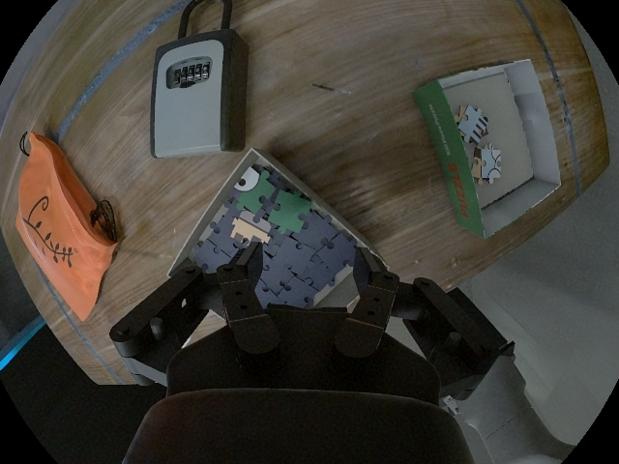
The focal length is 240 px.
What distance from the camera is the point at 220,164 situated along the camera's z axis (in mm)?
218

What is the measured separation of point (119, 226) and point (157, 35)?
24.5 centimetres

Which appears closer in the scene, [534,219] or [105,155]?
[105,155]

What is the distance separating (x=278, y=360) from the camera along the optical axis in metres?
0.058

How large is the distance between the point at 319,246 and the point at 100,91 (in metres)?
0.348

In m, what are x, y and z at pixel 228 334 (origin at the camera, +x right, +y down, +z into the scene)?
(-0.026, 0.033, 0.068)

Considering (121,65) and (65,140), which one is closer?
(121,65)

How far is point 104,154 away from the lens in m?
0.208

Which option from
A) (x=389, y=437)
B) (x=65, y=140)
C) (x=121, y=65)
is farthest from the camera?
(x=65, y=140)

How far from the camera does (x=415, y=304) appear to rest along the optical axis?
0.102 metres

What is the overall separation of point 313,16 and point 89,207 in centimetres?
35.8

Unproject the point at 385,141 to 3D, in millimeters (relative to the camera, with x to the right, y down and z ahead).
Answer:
(74, -88, 211)

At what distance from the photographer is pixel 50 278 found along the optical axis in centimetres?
26.5

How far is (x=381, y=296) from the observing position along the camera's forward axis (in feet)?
0.276

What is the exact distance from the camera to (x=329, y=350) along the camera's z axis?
64 mm

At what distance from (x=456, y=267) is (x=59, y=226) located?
0.547 m

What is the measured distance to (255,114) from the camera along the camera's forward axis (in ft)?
0.666
